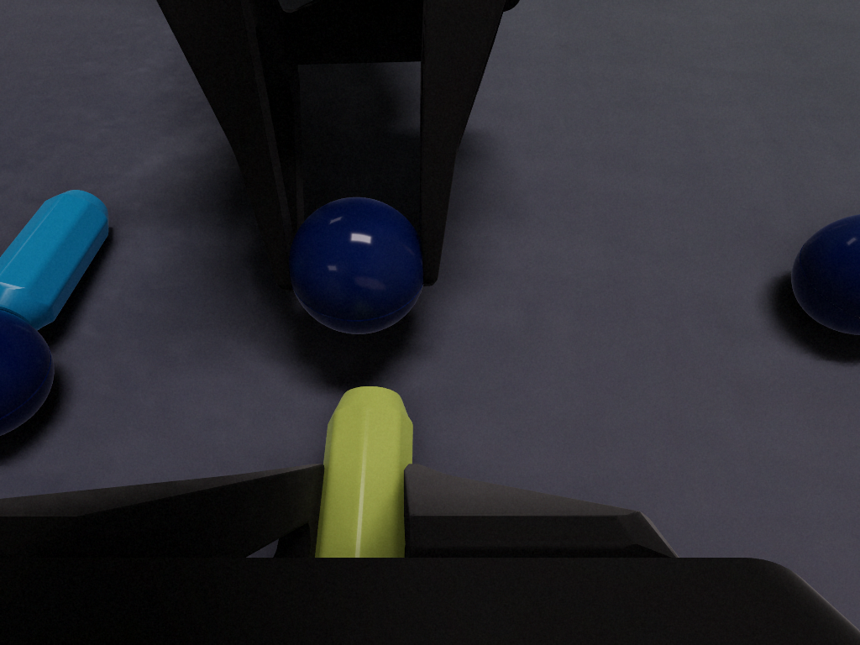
### fingers -> the dark blue ball at <369, 274>: lateral, vertical, depth?
right by 0.0cm, up by 4.6cm, forward by 1.2cm

